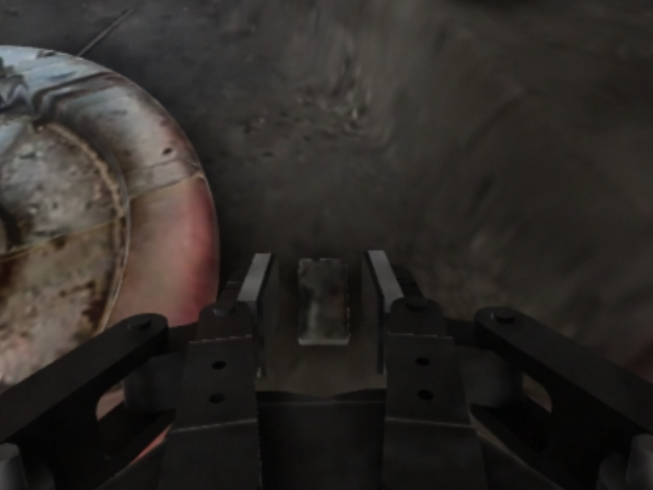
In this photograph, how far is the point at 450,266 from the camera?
180 millimetres

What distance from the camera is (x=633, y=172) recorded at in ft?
0.427

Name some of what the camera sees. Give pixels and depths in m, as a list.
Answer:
- small dark block [331, 295]: 0.165 m

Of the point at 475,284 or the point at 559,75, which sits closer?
the point at 559,75

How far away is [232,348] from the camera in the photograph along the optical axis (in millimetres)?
90

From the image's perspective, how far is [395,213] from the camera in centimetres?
18.9

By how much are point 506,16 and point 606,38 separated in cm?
3.2

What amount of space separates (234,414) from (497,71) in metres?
0.128

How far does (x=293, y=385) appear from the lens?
6.34 inches

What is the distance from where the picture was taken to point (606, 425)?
3.26 inches

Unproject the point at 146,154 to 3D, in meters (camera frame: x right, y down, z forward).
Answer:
(-0.068, -0.035, 0.174)

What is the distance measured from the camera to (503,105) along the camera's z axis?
147mm

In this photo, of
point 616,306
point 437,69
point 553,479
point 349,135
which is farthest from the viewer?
point 349,135

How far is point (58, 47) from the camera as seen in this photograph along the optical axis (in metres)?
0.230

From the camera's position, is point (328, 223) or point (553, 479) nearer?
point (553, 479)

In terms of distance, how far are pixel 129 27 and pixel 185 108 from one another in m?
0.068

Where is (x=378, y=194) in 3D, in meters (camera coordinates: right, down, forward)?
(0.021, -0.021, 0.193)

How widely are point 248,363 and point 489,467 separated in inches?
1.60
